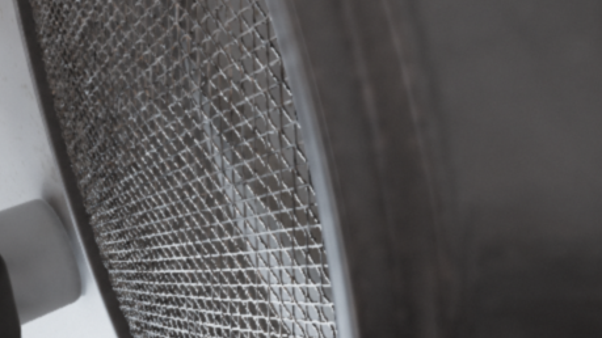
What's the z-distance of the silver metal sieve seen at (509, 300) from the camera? 111 millimetres.
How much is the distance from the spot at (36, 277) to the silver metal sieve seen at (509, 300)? 426 millimetres.
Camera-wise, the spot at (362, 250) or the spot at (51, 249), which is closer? The spot at (362, 250).
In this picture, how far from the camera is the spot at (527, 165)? 108 millimetres.
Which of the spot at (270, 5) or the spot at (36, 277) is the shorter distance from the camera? The spot at (270, 5).
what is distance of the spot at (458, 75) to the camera 103 millimetres.
